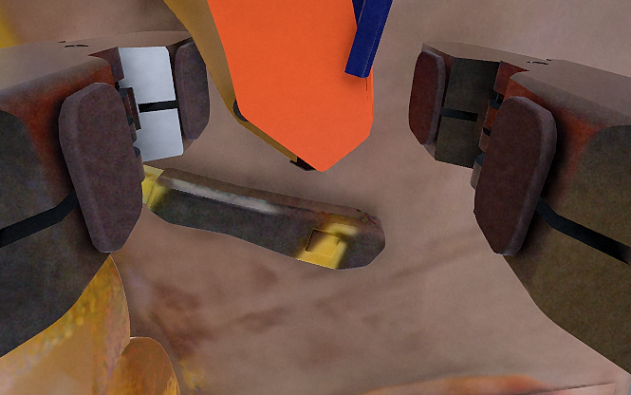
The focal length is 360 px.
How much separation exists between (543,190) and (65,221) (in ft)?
0.26

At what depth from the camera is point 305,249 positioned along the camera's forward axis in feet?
0.65

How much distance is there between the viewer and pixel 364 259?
0.20 meters

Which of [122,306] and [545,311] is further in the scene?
[122,306]

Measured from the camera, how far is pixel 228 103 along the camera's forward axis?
0.414 feet

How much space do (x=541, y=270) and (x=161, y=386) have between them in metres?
0.25

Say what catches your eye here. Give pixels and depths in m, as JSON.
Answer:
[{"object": "utility knife", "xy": [290, 219], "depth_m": 0.189}]

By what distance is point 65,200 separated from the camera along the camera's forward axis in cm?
6.2

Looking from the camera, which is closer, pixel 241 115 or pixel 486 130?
pixel 486 130

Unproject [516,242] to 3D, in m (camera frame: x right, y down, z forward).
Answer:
(0.038, 0.008, 0.067)

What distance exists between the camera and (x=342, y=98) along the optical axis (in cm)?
11.9

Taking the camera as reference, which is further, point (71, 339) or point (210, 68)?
point (71, 339)

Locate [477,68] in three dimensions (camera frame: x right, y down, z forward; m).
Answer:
(0.047, -0.037, 0.102)

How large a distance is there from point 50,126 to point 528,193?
0.253ft

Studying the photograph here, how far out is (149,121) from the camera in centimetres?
10.9

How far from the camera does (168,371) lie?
0.25m

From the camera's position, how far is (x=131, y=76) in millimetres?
101

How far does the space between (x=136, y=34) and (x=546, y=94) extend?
12.6cm
